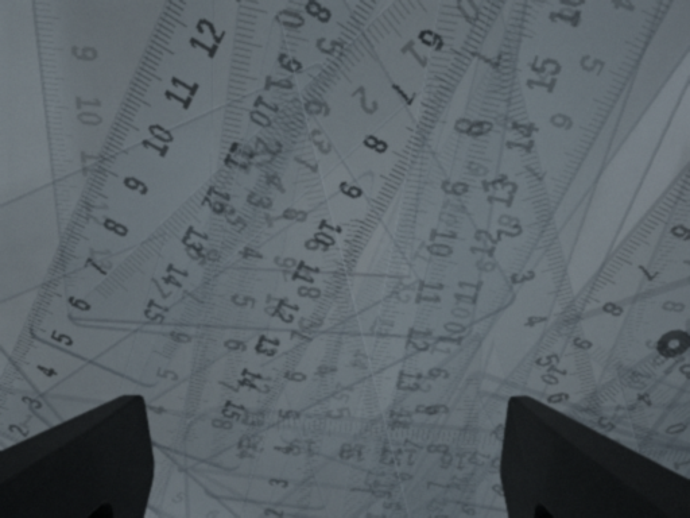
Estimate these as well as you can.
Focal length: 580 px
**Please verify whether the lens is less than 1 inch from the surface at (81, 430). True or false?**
false

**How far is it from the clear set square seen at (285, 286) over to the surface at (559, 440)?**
2.0 inches

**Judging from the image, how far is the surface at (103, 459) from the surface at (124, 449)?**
0.3 inches

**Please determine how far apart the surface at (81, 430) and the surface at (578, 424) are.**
2.2 inches

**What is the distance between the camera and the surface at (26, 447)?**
2.3 inches

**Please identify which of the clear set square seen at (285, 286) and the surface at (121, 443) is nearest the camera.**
the surface at (121, 443)

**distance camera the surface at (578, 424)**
2.6 inches

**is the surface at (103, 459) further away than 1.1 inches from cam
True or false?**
true

